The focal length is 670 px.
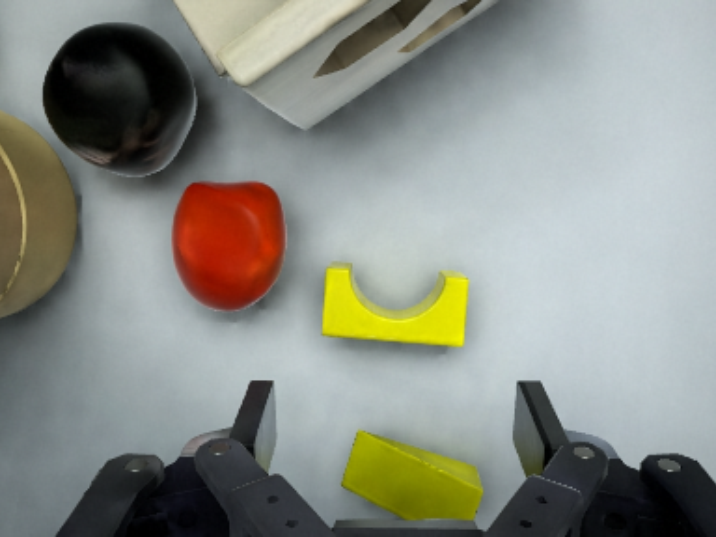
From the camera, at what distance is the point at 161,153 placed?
10.84 inches

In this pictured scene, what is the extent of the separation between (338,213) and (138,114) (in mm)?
96

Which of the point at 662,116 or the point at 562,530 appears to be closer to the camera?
the point at 562,530

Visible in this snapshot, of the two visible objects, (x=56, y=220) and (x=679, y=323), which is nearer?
(x=56, y=220)

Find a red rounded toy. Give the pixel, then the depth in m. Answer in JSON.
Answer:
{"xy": [230, 275], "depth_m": 0.267}

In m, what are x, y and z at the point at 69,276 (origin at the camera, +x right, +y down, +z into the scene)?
(-0.134, 0.004, 0.316)

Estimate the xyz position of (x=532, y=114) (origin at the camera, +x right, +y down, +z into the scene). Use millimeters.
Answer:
(78, -68, 298)

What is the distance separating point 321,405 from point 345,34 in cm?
19.3

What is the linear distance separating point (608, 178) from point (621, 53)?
5.4 centimetres

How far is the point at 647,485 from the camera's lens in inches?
6.04

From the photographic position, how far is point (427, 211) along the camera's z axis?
1.002 ft

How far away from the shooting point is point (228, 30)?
17.1 centimetres

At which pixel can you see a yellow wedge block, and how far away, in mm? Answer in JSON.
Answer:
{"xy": [418, 485], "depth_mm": 307}

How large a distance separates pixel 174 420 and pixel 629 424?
0.708ft

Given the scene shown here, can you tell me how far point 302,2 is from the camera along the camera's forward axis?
0.16 m

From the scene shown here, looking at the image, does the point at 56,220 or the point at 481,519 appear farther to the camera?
the point at 481,519

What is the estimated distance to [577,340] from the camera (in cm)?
31.1

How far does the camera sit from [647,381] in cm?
31.2

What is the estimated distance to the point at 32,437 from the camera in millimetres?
328

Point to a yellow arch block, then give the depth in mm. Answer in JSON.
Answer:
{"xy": [399, 325], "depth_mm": 281}
